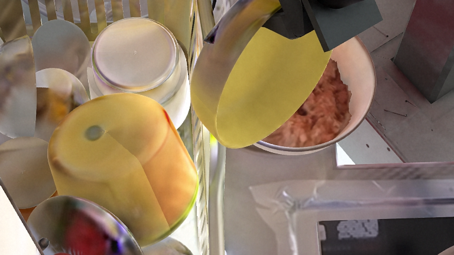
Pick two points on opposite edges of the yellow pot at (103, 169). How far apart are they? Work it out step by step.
Real size ≈ 16.3 cm
Opposite edges: (62, 119), (194, 203)
Size in the image = √((194 − 62)² + (203 − 119)²) = 156 px
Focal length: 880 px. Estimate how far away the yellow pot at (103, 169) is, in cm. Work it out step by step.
Distance from the camera = focal length × real size ÷ size in the image = 880 × 16.3 ÷ 156 = 91.9 cm
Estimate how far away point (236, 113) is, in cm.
78.7
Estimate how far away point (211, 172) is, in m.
0.862
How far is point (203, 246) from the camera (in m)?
0.924
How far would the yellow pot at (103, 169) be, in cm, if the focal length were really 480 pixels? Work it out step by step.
Distance from the camera = focal length × real size ÷ size in the image = 480 × 16.3 ÷ 156 = 50.2 cm
